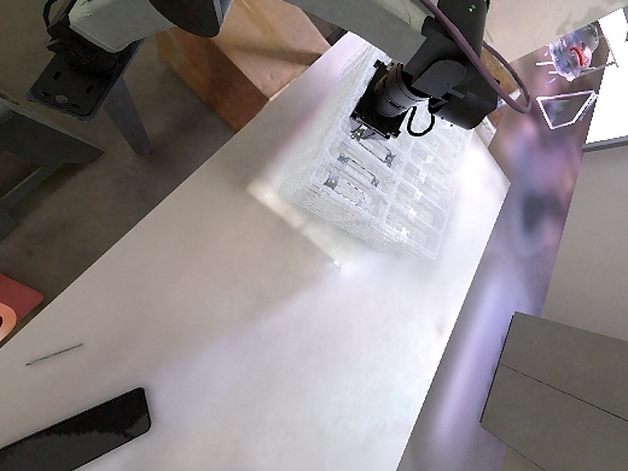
(1) What's the depth to the black phone at [19, 459] in centimeters? Digits only.
Solution: 54.4
(2) What's the depth to the point at [472, 120] in centimeters? Digits only.
Solution: 29.2
(3) What's the depth to the point at [7, 228] in centimeters? Digits only.
Solution: 108.4
(4) What's the depth to the point at [124, 396] in centimeters? Digits only.
Solution: 58.1
